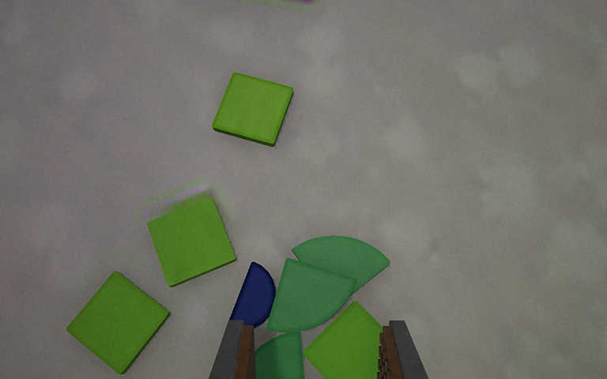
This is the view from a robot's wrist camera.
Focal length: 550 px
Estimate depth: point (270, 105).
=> 21.6 centimetres
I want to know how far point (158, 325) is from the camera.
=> 19.0 centimetres
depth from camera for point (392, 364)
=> 14.4 centimetres
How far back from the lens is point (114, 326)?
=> 19.0 centimetres
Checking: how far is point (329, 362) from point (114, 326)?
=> 7.6 centimetres
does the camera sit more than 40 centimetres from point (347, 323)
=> no
